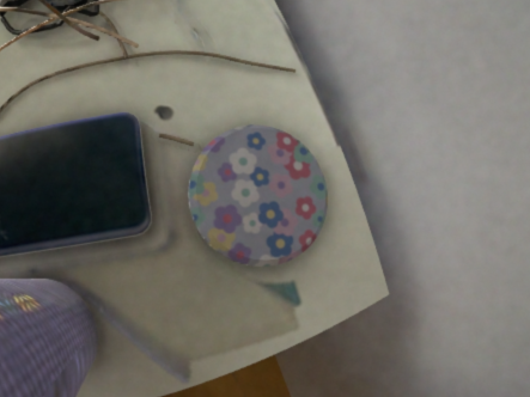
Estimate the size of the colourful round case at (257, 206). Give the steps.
Real size ≈ 9.1 cm
Opposite edges: (257, 125), (257, 266)
Size in the image = 266 - 125 = 141 px
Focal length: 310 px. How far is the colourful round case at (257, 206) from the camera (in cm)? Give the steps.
Distance = focal length × real size / size in the image = 310 × 9.1 / 141 = 20.0 cm
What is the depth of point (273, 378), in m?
0.83
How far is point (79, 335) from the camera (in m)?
0.12
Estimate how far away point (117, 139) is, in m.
0.18
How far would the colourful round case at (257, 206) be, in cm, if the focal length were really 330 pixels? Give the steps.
Distance = focal length × real size / size in the image = 330 × 9.1 / 141 = 21.3 cm
